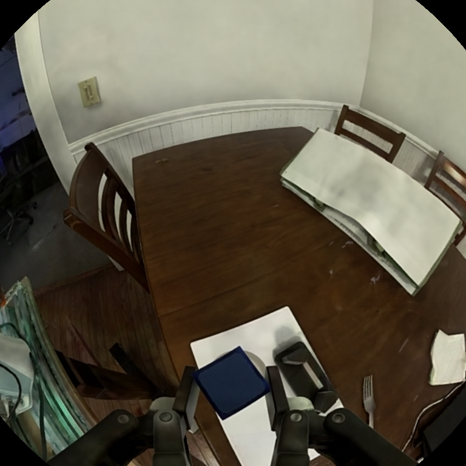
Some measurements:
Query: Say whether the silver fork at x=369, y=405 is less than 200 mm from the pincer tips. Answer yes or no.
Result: no
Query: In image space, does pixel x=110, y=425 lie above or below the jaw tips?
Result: below
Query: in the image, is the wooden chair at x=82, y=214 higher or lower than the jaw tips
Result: higher
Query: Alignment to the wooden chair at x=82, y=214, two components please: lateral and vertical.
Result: left by 295 mm, up by 109 mm
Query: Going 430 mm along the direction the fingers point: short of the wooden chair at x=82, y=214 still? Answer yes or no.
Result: no
